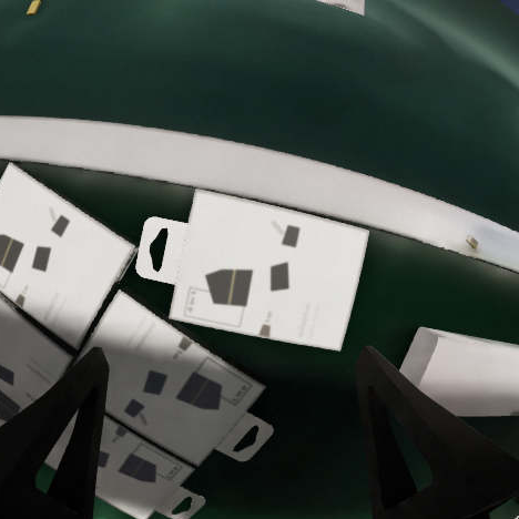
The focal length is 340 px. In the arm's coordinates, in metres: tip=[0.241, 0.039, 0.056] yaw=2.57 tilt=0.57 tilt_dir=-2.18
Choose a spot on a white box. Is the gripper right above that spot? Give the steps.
White box: at (260, 258)
Spot straight below the gripper: (226, 303)
Gap right in the image ≈ 0.024 m
Gap up in the image ≈ 0.032 m
Image right, in the arm's axes = (cos(yaw), sin(yaw)) = (cos(2.57), sin(2.57)) = (-0.841, 0.541)
Image up, in the arm's axes = (-sin(yaw), cos(yaw)) = (-0.541, -0.841)
Move = gap right × image right + gap up × image up = 0.024 × (-0.841, 0.541) + 0.032 × (-0.541, -0.841) = (-0.037, -0.014) m
New position = tip + move = (0.241, 0.039) + (-0.037, -0.014) = (0.204, 0.025) m
Length of the move = √((-0.037)² + (-0.014)²) = 0.040 m
Lined up (within 0.02 m)? 0.040 ≥ 0.02, so no
